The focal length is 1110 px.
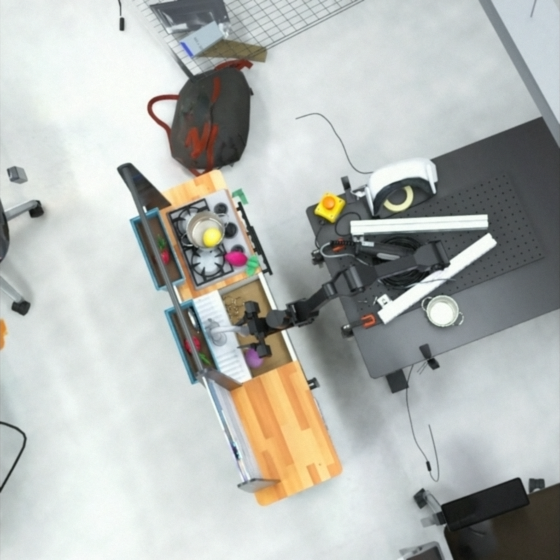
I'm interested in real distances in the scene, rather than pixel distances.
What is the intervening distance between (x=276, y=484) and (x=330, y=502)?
59.6 cm

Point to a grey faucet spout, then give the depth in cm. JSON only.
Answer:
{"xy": [215, 332], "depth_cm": 349.8}

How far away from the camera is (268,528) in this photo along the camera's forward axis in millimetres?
4127

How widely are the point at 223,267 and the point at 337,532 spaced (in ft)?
3.67

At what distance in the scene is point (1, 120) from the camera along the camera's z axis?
4.56 metres

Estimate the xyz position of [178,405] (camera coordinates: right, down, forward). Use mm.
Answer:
(-392, 482, 4254)

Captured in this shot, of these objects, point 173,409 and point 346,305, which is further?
point 173,409

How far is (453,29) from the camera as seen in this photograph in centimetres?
443.9

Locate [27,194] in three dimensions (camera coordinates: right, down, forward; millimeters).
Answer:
(-1023, -345, 4488)

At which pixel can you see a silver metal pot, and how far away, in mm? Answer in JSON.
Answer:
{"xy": [193, 231], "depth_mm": 3747}

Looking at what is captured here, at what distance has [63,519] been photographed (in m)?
4.21

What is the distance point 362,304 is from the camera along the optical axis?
3519 mm

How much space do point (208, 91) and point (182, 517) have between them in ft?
5.41

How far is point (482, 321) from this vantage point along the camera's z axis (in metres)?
3.48

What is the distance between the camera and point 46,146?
4521mm

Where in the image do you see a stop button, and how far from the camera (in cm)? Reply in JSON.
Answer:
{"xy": [327, 209], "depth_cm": 354.6}

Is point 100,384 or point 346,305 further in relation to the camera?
point 100,384

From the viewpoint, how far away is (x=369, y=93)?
4.42m

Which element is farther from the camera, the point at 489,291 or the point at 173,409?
the point at 173,409

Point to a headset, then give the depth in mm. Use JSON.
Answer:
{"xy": [392, 174], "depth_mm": 3513}

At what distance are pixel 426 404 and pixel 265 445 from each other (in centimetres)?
81.0
